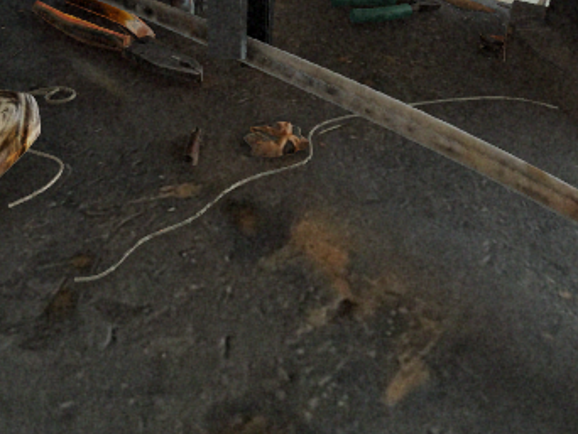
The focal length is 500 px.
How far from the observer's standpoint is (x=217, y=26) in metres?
0.241

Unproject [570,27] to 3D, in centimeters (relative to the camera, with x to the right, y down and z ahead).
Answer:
(25.9, -16.2, 38.0)

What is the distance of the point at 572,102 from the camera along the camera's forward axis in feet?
1.143

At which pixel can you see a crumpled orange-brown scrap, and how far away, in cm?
[271,146], 28.3 cm

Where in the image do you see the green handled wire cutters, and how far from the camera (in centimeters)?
(411, 5), 45.0 centimeters

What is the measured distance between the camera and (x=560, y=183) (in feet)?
0.637

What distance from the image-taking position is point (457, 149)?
21.0 cm

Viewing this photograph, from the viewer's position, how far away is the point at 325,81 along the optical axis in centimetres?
23.2

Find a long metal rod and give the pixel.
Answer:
[484,159]

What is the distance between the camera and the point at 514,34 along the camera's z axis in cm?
39.1

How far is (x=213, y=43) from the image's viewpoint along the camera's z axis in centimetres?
24.6

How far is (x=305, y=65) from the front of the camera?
0.237m

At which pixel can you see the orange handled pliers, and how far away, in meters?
(132,51), 0.344 meters

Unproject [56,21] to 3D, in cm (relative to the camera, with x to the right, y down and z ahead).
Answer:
(-20.0, -16.7, 37.4)
